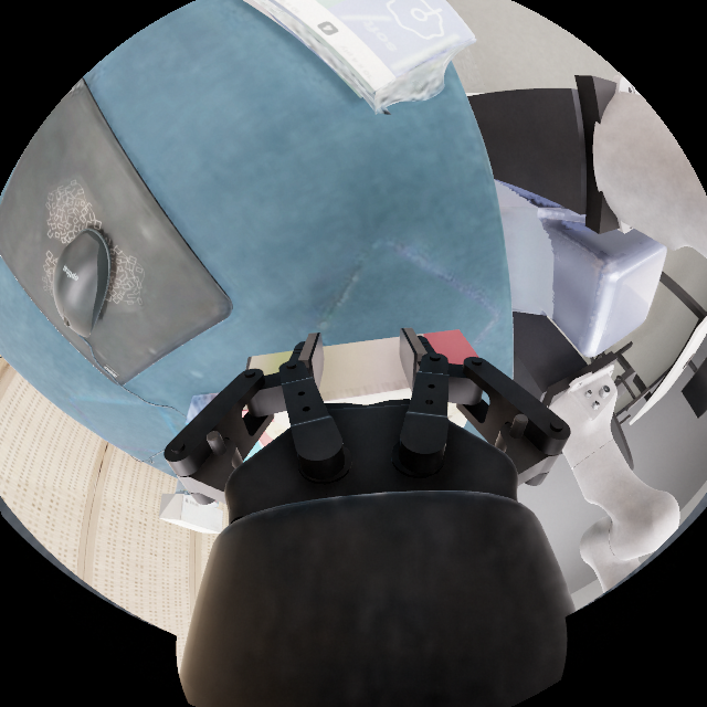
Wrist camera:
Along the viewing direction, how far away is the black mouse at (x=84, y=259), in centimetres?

12.3 centimetres

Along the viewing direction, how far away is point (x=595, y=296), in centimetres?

26.0 centimetres

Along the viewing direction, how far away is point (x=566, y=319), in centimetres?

36.2 centimetres

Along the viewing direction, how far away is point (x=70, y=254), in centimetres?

11.5 centimetres

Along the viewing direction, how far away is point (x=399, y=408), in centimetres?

8.8 centimetres

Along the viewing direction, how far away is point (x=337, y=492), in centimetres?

5.9 centimetres

